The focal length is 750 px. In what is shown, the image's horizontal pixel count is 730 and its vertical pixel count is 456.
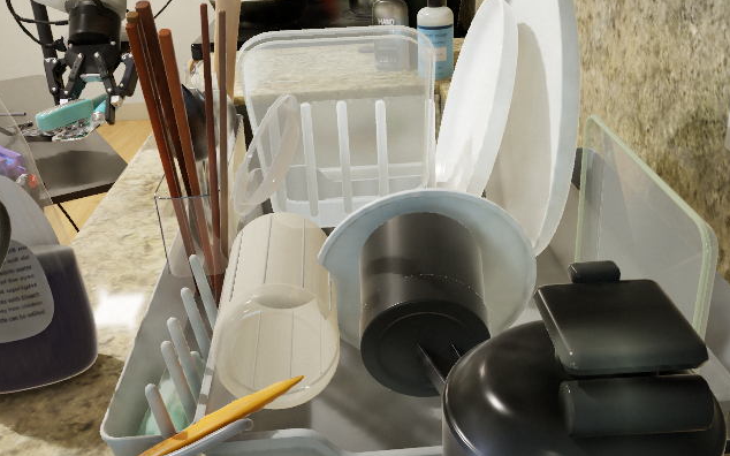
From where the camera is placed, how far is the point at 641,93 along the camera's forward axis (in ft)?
2.39

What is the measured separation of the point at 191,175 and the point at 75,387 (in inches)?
8.19

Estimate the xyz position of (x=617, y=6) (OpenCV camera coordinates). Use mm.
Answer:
(265, -232, 780)

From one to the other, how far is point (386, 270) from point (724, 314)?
0.24 m

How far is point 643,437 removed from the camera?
21.2 centimetres

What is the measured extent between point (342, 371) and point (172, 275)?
0.15 m

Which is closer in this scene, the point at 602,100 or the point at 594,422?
the point at 594,422

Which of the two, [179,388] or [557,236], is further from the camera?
[557,236]

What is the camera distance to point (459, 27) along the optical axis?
173.0 centimetres

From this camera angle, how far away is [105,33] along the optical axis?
1.08m

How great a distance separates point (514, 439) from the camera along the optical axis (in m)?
0.22

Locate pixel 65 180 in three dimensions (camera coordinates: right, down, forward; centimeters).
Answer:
(-54.1, -8.6, 134.3)

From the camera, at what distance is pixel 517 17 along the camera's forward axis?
65.5cm

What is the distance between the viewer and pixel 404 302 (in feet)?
1.31

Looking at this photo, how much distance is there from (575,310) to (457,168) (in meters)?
0.49

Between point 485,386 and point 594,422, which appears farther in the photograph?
point 485,386

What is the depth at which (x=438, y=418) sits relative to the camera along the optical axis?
50.1 centimetres
